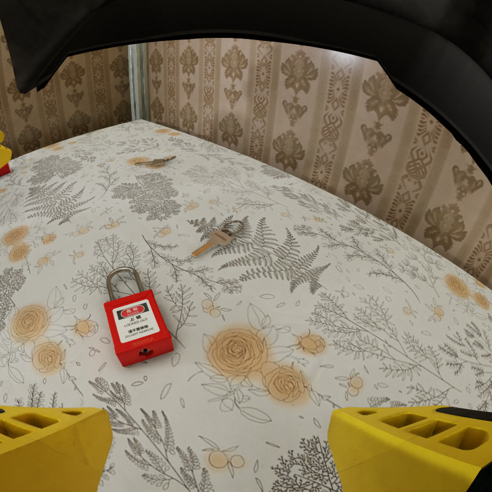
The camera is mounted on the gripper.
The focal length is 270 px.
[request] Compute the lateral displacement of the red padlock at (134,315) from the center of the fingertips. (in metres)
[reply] 0.059 meters left
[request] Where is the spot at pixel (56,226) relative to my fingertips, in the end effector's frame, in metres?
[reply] 0.197 meters left, 0.075 meters up, 0.217 meters forward
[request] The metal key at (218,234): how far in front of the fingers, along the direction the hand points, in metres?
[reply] 0.207 meters
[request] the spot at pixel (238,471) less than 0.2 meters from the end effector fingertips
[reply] Yes
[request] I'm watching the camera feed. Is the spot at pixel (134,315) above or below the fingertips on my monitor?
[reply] Above
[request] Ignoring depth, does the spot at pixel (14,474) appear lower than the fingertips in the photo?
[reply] Yes
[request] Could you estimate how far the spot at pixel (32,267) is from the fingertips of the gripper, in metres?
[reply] 0.252 meters
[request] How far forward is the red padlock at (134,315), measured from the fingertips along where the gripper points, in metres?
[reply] 0.104 meters
